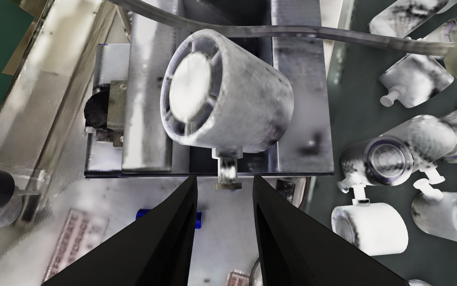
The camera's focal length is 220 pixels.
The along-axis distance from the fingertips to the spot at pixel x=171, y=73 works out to 3 centimetres.
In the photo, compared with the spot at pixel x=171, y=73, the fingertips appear lower.
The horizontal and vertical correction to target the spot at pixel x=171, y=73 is 3 centimetres left and 5 centimetres up.
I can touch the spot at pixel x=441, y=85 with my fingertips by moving 24 centimetres right, 1 centimetre up and 15 centimetres forward.
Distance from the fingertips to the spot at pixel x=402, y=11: 33 centimetres.
